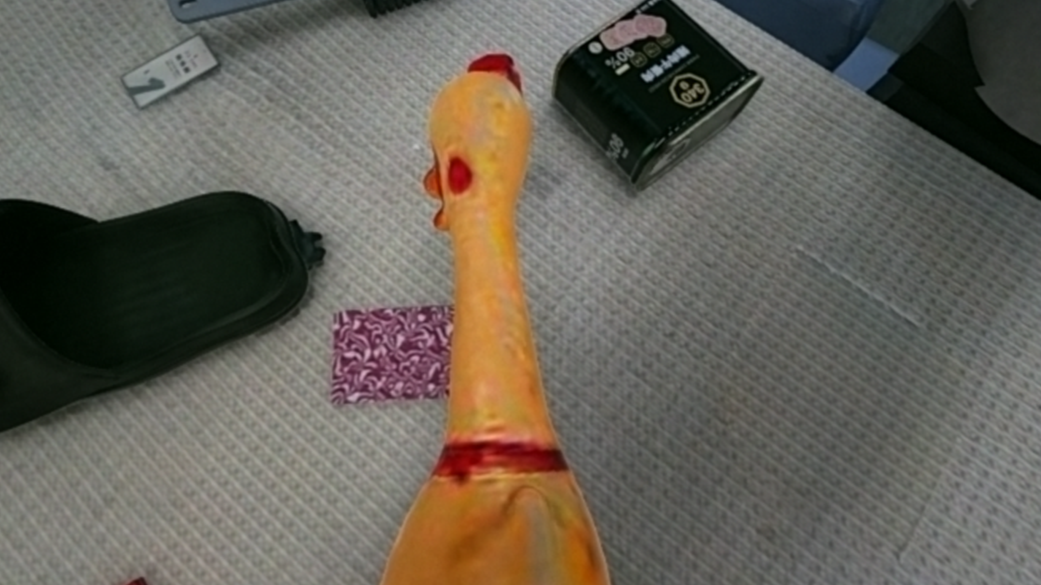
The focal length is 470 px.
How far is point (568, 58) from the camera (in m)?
0.294
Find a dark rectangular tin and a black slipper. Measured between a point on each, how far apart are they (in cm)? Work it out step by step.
Dark rectangular tin: pixel (669, 96), depth ~ 28.3 cm
Black slipper: pixel (42, 313), depth ~ 28.2 cm
Offset across the image ~ 39.9 cm
Depth offset = 28.3 - 28.2 = 0.1 cm
Distance = sqrt(offset across the image**2 + depth offset**2) = sqrt(39.9**2 + 0.1**2) = 39.9 cm
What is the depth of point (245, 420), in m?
0.286
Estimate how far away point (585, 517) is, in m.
0.143
